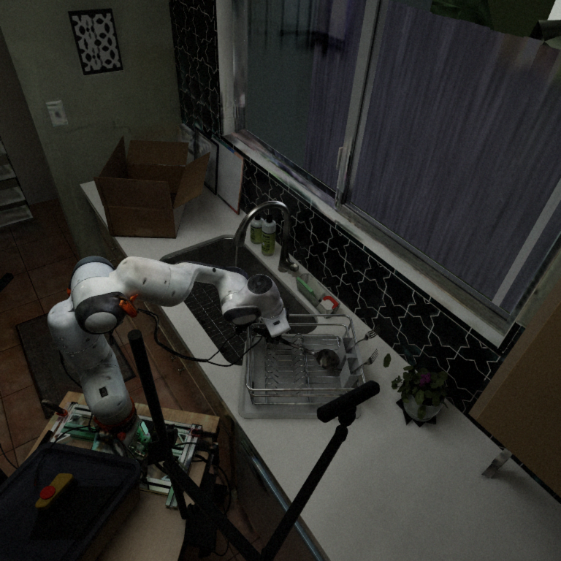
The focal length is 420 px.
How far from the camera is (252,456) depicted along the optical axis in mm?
1398

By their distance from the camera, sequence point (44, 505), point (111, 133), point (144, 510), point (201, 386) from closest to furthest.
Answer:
point (44, 505) < point (144, 510) < point (201, 386) < point (111, 133)

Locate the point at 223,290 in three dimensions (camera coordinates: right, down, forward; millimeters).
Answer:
(-167, 29, 1247)

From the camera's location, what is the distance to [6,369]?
2495 mm

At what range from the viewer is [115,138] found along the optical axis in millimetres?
2314

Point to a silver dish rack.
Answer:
(248, 386)

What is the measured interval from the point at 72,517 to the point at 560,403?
1.19m

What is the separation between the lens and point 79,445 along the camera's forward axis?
4.833 feet

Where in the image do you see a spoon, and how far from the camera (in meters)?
(326,361), 1.486 meters

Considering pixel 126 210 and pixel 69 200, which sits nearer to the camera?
pixel 126 210

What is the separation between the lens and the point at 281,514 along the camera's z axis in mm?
1390

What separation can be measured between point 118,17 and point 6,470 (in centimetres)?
225.1

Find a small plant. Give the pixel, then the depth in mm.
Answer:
(422, 395), 1286 mm

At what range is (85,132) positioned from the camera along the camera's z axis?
7.239 ft

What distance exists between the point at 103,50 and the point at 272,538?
7.110ft

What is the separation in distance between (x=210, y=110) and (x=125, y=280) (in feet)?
4.66

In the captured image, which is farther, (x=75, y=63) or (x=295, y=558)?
(x=75, y=63)

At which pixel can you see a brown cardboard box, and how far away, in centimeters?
[157,197], 186.2 centimeters

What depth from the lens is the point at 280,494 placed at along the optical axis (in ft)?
4.32

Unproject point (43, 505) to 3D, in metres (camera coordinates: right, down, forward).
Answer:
(-0.615, 0.583, 1.097)

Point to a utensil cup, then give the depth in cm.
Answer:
[349,365], 142.8 cm

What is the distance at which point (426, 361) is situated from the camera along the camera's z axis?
1.47 m
